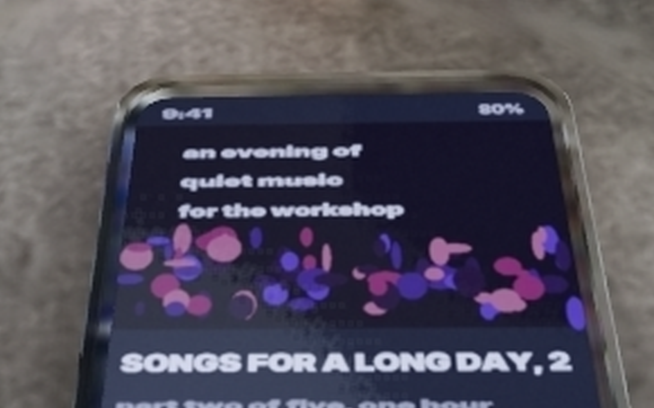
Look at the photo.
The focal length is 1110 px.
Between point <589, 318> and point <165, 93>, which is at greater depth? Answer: It's point <165, 93>.
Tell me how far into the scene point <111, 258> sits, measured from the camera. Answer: 6.3 inches, roughly.
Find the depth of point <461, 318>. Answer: Roughly 6.0 inches from the viewpoint.
